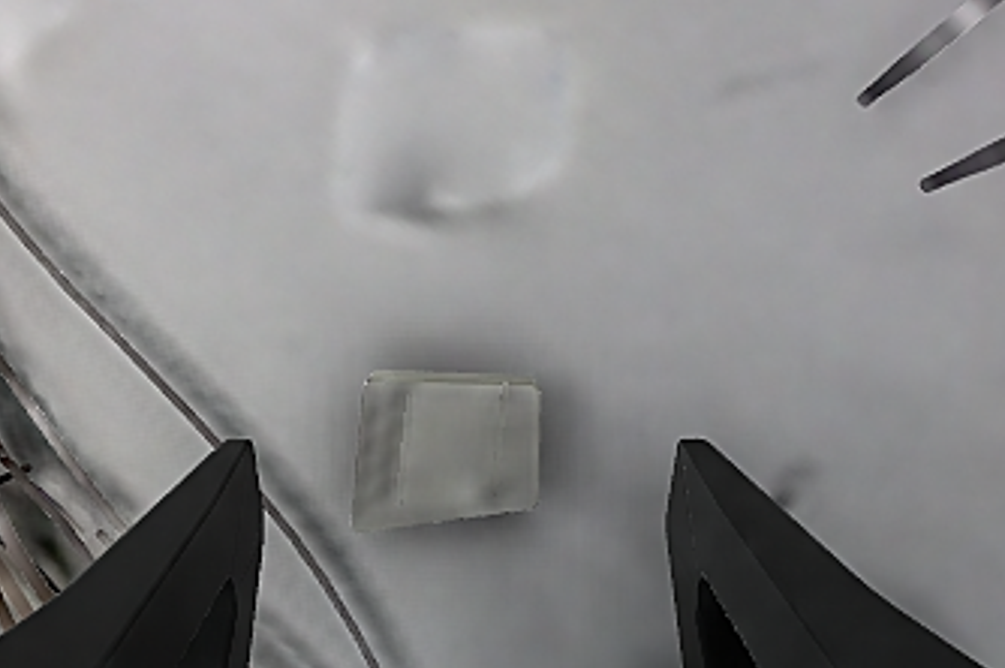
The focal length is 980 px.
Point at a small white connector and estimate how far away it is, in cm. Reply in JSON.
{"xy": [452, 422], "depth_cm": 13.8}
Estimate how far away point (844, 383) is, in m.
0.147
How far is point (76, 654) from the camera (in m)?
0.067
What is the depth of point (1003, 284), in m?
0.146
